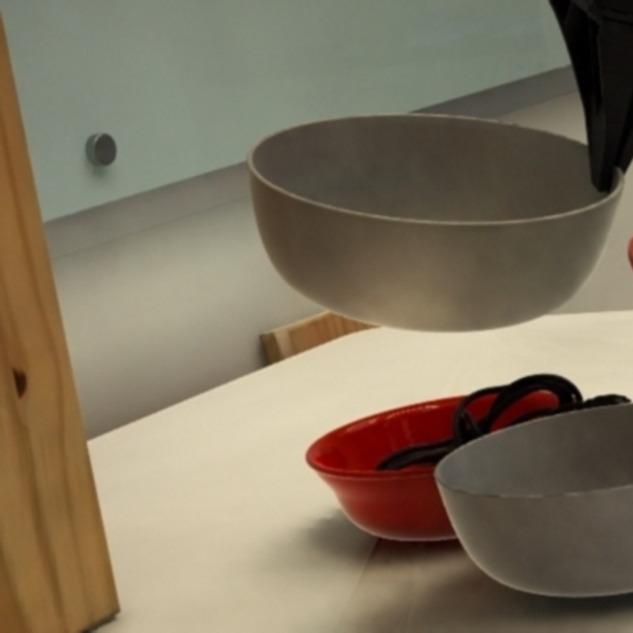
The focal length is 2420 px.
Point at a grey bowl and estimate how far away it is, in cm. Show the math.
Position in the image: (512, 253)
Edge pixels: (255, 222), (614, 222)
Span in pixels = 614 - 255 = 359 px
Physical span ≈ 15.7 cm
Distance from the camera = focal length · physical span / span in pixels = 2420 · 15.7 / 359 = 105.8 cm
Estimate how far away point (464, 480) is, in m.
1.249
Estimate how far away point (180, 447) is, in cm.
167.1
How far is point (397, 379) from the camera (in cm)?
177.4
